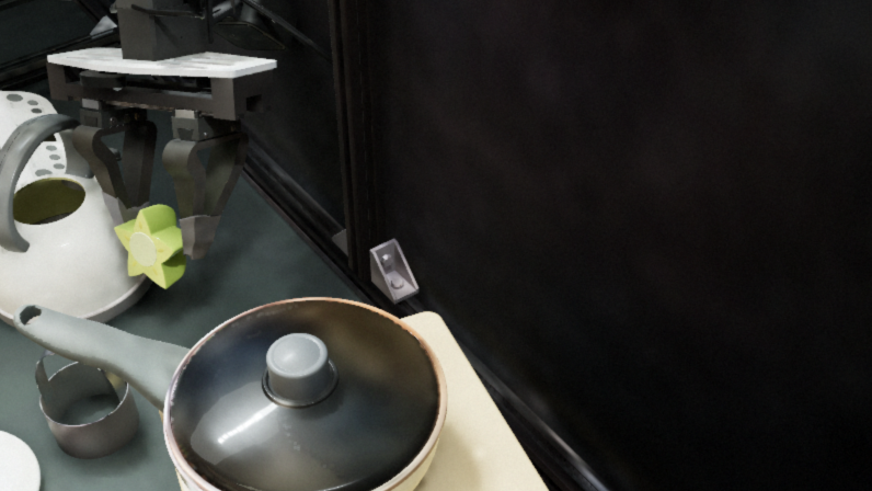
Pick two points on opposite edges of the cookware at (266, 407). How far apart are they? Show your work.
Actual size: about 11.9 cm
Edge pixels: (164, 407), (446, 407)
Size in pixels = 446 - 164 = 282 px
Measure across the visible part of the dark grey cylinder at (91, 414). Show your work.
Actual size: about 6.1 cm
Edge pixels: (40, 396), (136, 431)
Size in pixels = sqrt((136 - 40)^2 + (431 - 396)^2) = 102 px
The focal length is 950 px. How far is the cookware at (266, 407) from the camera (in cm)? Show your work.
Depth = focal length * actual size / size in pixels = 950 * 11.9 / 282 = 40.1 cm
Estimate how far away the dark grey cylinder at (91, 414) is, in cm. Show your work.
Depth = focal length * actual size / size in pixels = 950 * 6.1 / 102 = 56.8 cm
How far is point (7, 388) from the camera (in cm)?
62.8
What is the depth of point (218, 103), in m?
0.515
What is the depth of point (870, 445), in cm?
35.0
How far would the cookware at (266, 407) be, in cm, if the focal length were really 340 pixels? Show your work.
Depth = focal length * actual size / size in pixels = 340 * 11.9 / 282 = 14.3 cm
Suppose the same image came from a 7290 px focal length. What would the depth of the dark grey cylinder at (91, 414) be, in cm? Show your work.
Depth = focal length * actual size / size in pixels = 7290 * 6.1 / 102 = 436.0 cm
